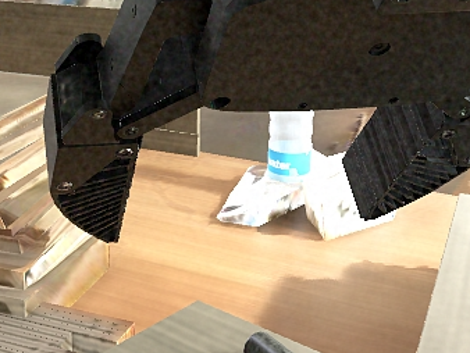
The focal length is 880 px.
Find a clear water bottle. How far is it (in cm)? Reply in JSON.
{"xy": [284, 160], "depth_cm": 132.3}
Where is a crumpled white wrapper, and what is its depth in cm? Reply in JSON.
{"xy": [245, 206], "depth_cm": 127.9}
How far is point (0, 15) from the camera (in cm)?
171.2
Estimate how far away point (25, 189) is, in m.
1.013
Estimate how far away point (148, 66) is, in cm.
23.1
